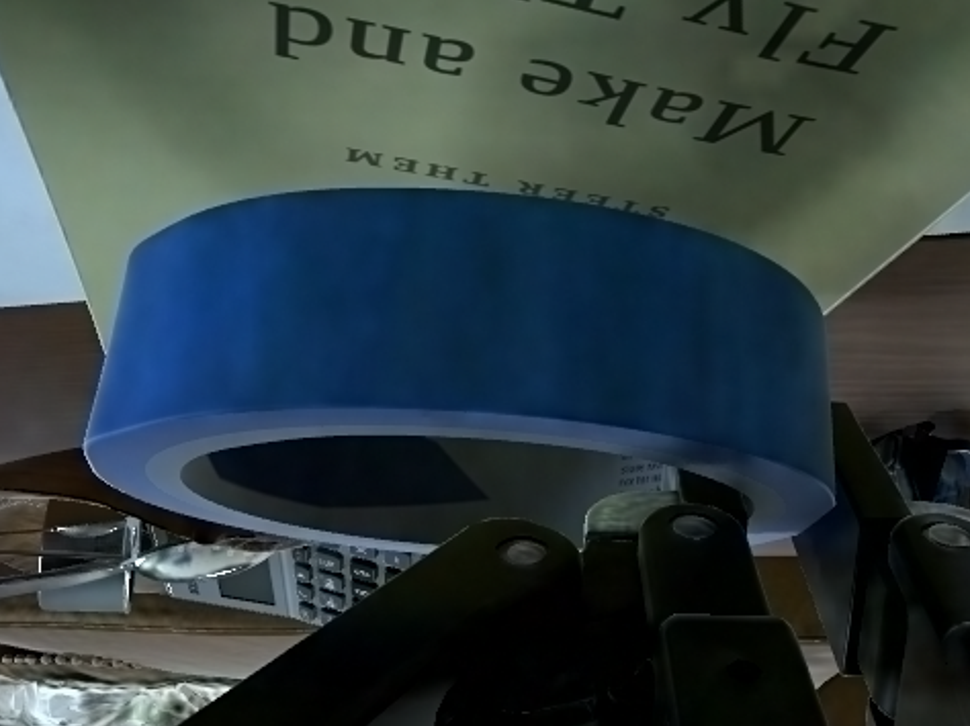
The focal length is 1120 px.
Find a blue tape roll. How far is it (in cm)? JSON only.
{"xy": [475, 365], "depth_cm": 10.9}
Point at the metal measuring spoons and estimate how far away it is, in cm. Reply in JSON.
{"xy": [160, 563], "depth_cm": 40.7}
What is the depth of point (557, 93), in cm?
14.1
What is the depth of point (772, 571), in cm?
105.3
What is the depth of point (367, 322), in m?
0.111
